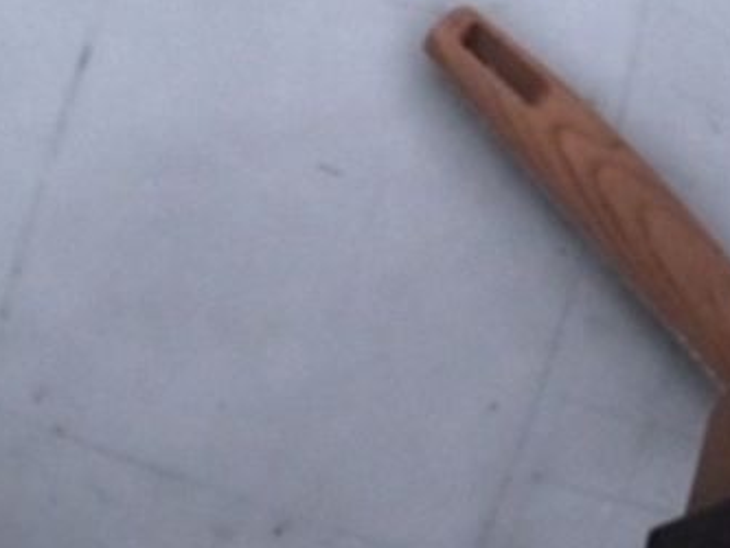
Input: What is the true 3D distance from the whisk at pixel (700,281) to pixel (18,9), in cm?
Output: 16.9 centimetres
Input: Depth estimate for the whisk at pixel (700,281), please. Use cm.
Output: 15.2 centimetres
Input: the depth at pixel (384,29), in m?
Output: 0.168 metres
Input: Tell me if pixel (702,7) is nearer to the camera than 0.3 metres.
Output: yep
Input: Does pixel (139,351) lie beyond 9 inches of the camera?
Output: nope
